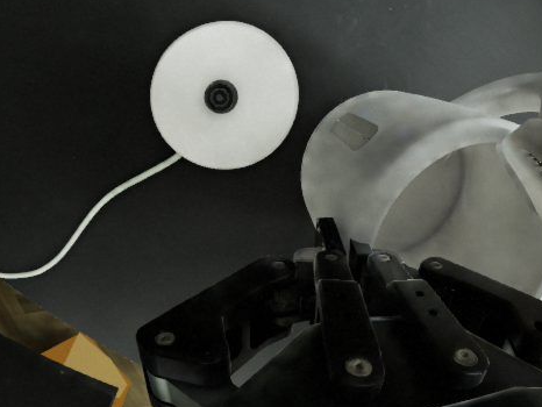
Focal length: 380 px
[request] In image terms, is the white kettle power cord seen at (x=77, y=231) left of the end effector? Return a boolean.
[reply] True
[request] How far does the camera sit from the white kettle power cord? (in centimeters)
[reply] ~35.6cm.
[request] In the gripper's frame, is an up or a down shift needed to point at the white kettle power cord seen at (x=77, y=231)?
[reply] Down.
